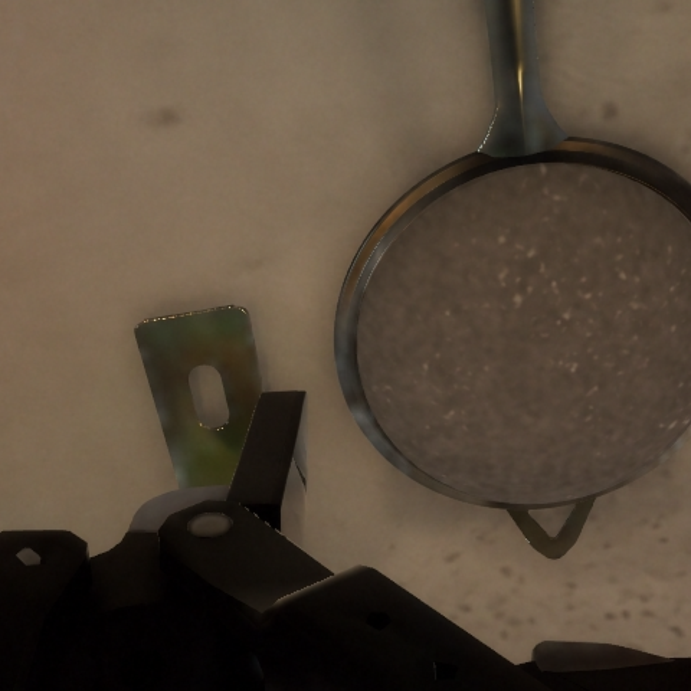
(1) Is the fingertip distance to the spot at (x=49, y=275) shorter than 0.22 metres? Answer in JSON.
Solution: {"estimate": true}
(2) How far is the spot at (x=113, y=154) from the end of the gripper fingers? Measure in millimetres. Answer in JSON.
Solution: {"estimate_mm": 92}
